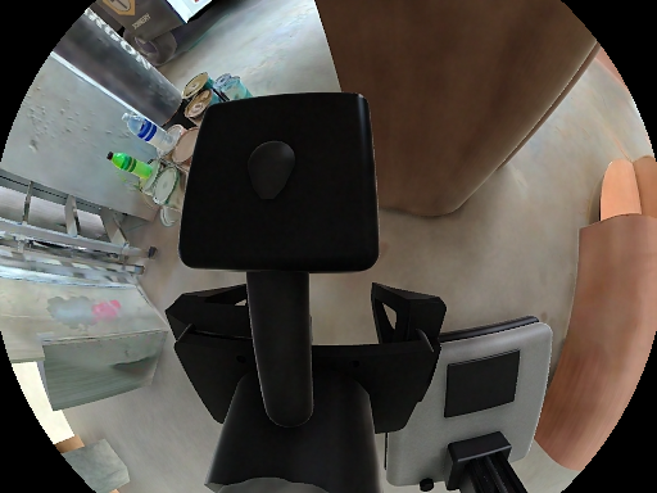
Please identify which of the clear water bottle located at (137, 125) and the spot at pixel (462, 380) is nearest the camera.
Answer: the spot at pixel (462, 380)
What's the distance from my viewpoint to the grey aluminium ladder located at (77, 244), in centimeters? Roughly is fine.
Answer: 53 cm
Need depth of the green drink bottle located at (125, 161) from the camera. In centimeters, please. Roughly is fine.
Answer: 60 cm
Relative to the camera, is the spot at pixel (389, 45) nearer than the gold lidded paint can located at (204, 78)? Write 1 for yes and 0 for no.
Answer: 1
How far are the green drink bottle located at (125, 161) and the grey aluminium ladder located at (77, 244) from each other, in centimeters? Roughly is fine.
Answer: 38 cm
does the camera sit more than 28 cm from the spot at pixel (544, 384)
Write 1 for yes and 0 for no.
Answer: 1
